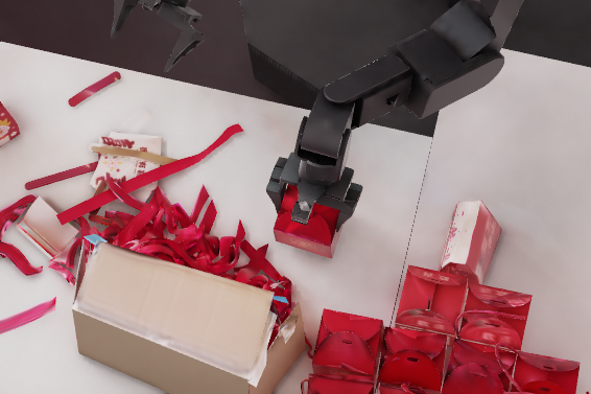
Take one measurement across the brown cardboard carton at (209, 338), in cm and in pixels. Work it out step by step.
Real size ≈ 36.5 cm
Opposite edges: (74, 294), (292, 366)
Size in pixels = sqrt((292 - 74)^2 + (366 - 294)^2) = 230 px
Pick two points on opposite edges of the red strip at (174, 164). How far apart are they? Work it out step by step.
Real size ≈ 21.4 cm
Opposite edges: (124, 191), (243, 129)
Size in pixels = sqrt((243 - 124)^2 + (191 - 129)^2) = 134 px
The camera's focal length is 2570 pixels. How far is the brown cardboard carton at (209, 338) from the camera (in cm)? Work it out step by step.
Depth = focal length * real size / size in pixels = 2570 * 36.5 / 230 = 407.8 cm
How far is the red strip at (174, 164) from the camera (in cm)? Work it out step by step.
Depth = focal length * real size / size in pixels = 2570 * 21.4 / 134 = 410.4 cm
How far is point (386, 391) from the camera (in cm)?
386.3
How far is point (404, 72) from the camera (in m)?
3.901
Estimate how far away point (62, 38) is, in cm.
493.6
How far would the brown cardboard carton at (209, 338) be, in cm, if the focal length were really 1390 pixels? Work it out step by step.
Depth = focal length * real size / size in pixels = 1390 * 36.5 / 230 = 220.6 cm
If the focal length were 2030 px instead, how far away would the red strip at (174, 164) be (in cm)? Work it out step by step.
Depth = focal length * real size / size in pixels = 2030 * 21.4 / 134 = 324.2 cm
